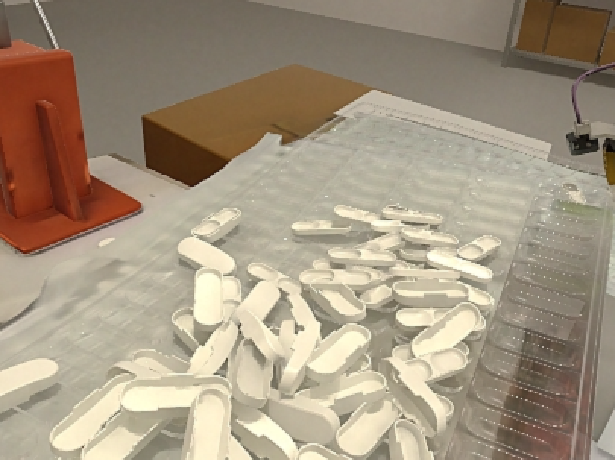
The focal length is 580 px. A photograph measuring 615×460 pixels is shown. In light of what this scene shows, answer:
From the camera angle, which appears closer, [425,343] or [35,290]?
[425,343]

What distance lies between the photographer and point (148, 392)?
1.258 feet

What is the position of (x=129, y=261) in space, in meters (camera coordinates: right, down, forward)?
(-0.172, 0.030, 0.578)

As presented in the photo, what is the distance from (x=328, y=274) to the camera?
0.505 metres

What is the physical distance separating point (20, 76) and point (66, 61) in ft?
0.181

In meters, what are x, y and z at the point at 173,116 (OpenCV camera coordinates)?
(-0.294, -0.253, 1.293)

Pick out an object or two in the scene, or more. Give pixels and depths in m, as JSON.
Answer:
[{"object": "orange metal stand", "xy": [37, 201], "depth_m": 0.735}, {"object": "white insert", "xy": [354, 283], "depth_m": 0.494}, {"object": "white shell", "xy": [220, 346], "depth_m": 0.413}]

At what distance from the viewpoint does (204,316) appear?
465 mm

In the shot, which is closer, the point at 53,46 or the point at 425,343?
the point at 425,343

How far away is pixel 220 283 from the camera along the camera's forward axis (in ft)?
1.632

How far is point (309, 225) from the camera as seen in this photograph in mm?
614

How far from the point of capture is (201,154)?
115.8 centimetres

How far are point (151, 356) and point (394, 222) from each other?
0.269 meters

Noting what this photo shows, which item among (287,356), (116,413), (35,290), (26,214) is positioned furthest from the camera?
(26,214)

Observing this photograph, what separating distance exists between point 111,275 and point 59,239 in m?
0.180

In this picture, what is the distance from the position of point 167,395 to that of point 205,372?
27mm

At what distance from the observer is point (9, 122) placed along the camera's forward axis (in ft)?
2.203

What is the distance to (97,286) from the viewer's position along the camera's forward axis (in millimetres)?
542
